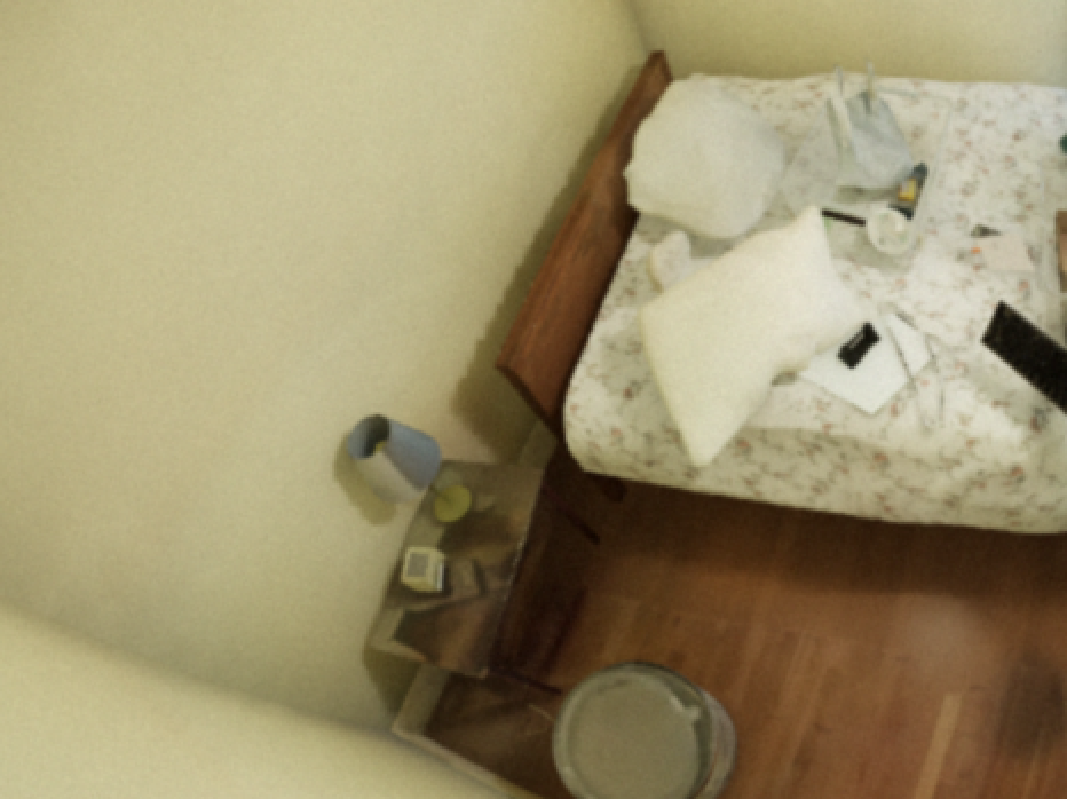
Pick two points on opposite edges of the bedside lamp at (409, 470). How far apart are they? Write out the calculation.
Physical size ≈ 20.7 cm
Endpoints: (396, 503), (425, 433)
Apparent size = √((425 - 396)² + (503 - 433)²) = 76 px
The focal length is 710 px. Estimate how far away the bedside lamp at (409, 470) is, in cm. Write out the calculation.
Distance from the camera = focal length · physical size / apparent size = 710 · 20.7 / 76 = 193.4 cm
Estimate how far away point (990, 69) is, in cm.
238.8
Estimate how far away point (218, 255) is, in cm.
136.6
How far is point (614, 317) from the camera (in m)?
2.126
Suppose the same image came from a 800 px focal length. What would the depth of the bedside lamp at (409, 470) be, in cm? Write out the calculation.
Distance from the camera = focal length · physical size / apparent size = 800 · 20.7 / 76 = 217.9 cm
